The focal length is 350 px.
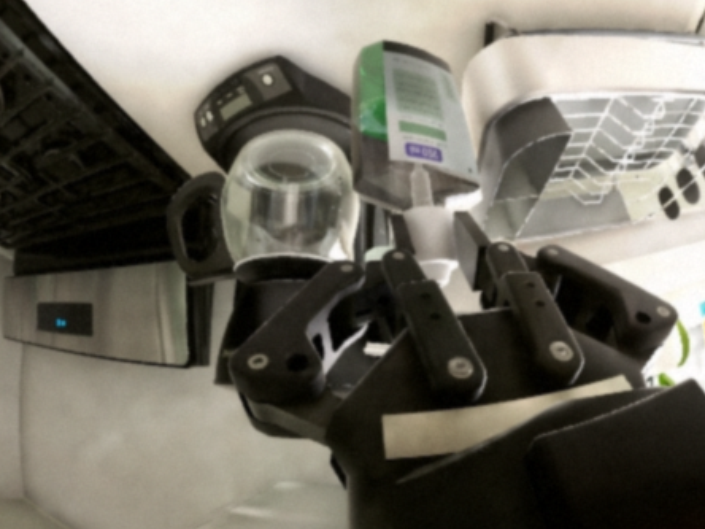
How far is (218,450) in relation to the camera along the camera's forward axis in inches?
21.87

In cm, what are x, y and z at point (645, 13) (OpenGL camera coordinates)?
(31.5, 25.1, -21.0)

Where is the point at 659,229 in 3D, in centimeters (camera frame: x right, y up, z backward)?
(58.9, 4.5, -49.6)

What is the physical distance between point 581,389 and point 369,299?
73mm

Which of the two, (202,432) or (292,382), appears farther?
(202,432)

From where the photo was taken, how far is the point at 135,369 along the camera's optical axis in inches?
25.16

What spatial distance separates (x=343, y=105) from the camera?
0.336 meters

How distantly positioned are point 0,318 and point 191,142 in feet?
3.096

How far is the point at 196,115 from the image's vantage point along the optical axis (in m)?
0.348

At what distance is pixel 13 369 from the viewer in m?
0.695

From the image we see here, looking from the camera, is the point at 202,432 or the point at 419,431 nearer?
the point at 419,431

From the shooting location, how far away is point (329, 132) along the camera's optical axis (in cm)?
35.2

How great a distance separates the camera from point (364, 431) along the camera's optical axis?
67mm

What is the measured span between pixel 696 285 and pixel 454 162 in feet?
2.074

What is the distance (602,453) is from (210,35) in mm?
368

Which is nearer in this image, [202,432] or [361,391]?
[361,391]

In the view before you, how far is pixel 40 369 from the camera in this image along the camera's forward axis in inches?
27.62
